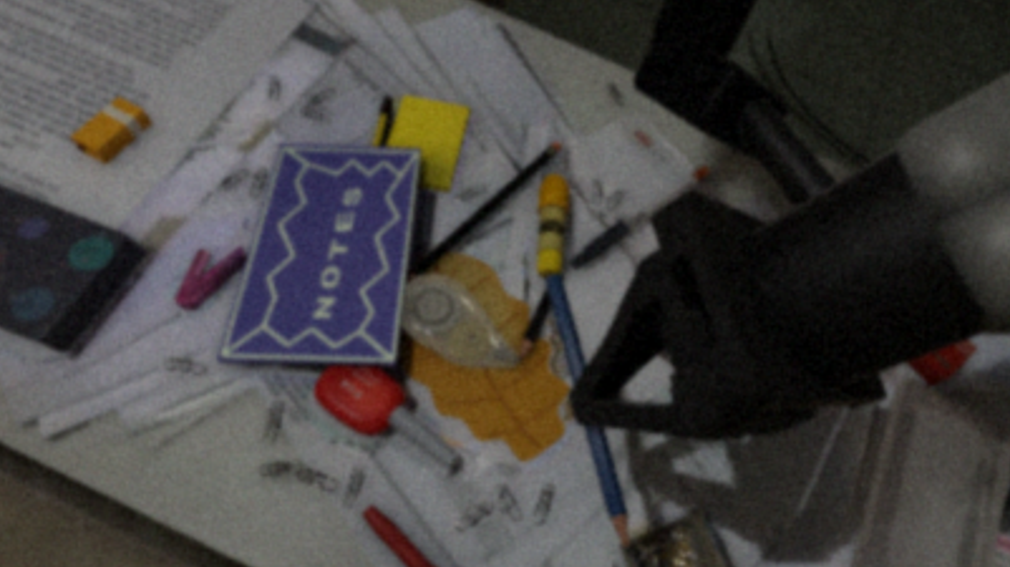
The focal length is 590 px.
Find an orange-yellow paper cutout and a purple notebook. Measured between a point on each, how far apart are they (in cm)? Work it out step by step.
Orange-yellow paper cutout: pixel (502, 409), depth ≈ 34.9 cm
Purple notebook: pixel (313, 238), depth ≈ 36.5 cm
Offset across the image ≈ 15.6 cm
Depth offset = 36.5 − 34.9 = 1.6 cm
Total distance = √(offset across the image² + depth offset²) = √(15.6² + 1.6²) = 15.7 cm
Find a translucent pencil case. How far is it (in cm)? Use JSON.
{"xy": [945, 555], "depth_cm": 33.6}
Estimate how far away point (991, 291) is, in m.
0.144
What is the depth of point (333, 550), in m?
0.310
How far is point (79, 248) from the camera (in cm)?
33.0
